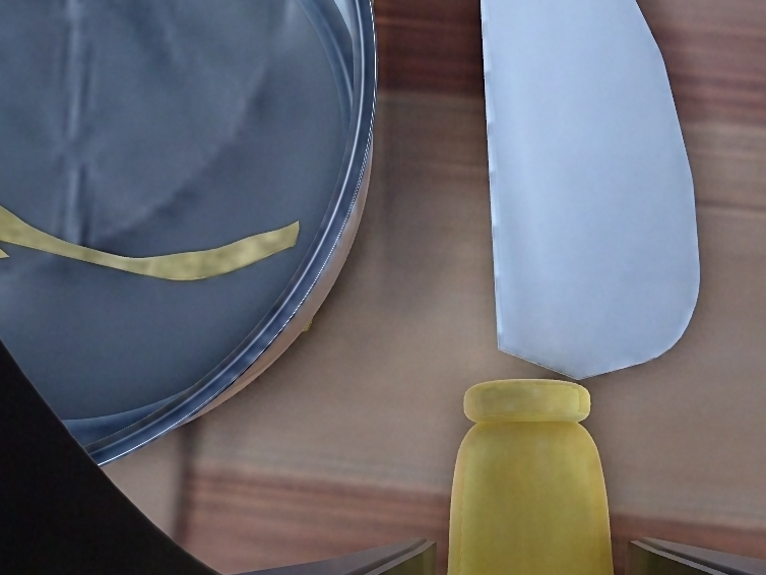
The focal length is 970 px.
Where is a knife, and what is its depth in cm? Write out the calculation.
Location: (615, 131)
Endpoints: (487, 148), (682, 138)
Size in pixels = √((682 - 487)² + (148 - 138)²) = 195 px
Actual size ≈ 2.5 cm
Depth = focal length · actual size / size in pixels = 970 · 2.5 / 195 = 12.4 cm
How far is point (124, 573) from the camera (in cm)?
3.2
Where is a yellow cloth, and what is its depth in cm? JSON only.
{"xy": [175, 270], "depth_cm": 14.1}
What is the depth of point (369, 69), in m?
0.115
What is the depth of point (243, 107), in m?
0.146
